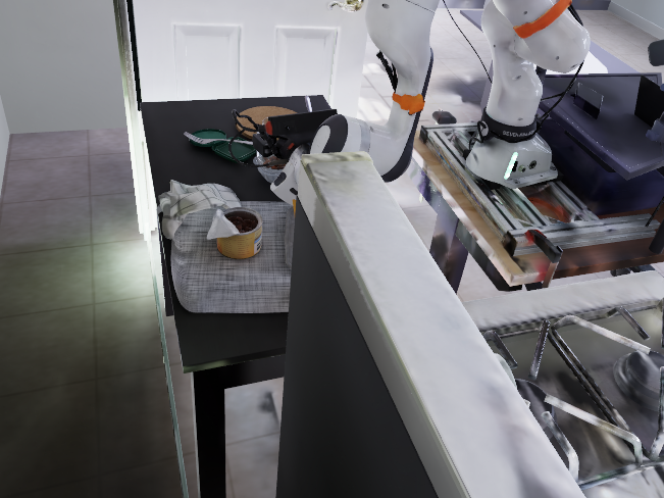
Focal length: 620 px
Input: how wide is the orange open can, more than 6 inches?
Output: No.
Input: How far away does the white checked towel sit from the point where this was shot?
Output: Approximately 46.2 inches.
